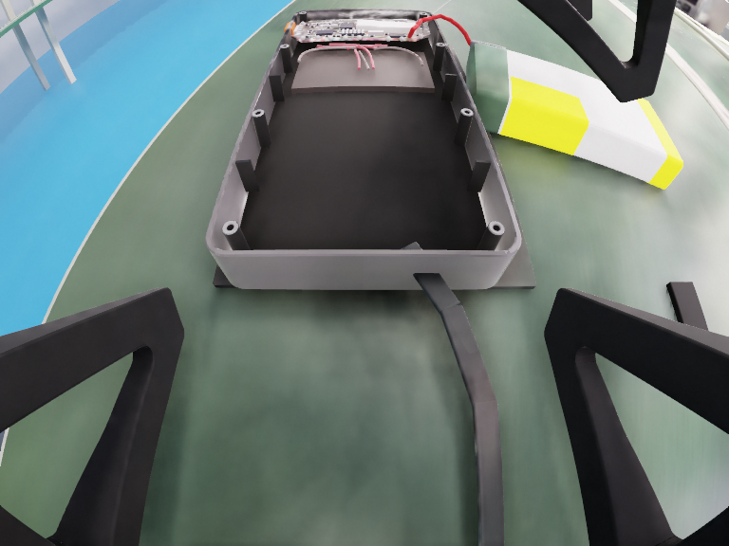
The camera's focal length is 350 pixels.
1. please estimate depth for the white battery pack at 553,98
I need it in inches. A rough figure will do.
about 5 in
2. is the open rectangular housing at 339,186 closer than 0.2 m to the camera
yes
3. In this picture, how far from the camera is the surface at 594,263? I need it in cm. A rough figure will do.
about 11 cm
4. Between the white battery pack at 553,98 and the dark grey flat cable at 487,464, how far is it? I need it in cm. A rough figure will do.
about 14 cm
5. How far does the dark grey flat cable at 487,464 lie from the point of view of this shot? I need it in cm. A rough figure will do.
about 7 cm
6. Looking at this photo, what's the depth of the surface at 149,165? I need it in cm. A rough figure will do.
about 13 cm
